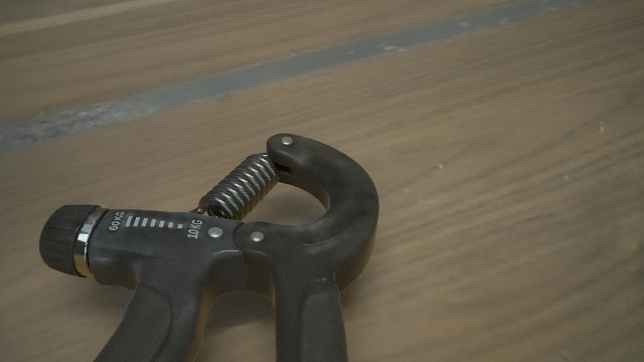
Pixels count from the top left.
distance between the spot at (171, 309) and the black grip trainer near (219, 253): 23mm
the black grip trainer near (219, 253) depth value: 187mm
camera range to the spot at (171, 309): 171mm
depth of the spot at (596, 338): 219mm
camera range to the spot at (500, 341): 218mm
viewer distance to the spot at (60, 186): 269mm
